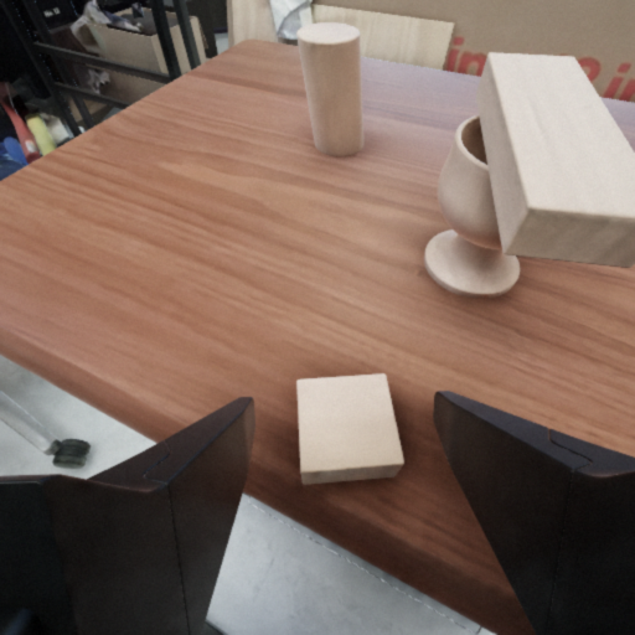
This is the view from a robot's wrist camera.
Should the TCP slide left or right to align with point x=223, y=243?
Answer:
Left, that's it.
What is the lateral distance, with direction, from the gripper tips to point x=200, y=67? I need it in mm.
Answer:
My estimate is 105 mm left.
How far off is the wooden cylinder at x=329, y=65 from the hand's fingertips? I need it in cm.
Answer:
Estimated at 16.7 cm.
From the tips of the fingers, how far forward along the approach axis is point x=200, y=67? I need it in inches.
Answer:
I'd say 9.8 in.
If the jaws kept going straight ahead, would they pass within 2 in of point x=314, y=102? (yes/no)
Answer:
No.
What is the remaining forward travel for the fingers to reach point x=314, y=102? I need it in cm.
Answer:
11.9 cm or so.
